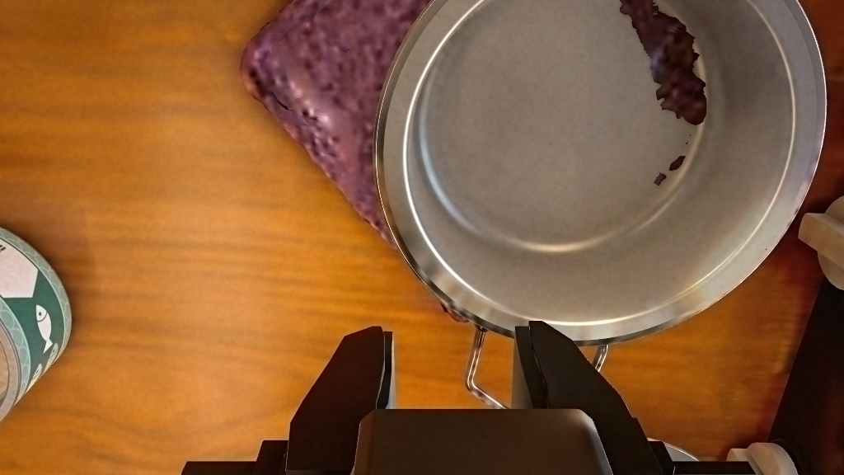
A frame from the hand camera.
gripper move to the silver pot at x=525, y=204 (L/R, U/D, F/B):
2.3 cm to the right, 2.1 cm up, 4.9 cm forward
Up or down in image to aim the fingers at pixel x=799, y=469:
down
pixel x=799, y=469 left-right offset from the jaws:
11.9 cm to the right
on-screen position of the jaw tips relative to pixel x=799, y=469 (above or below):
above
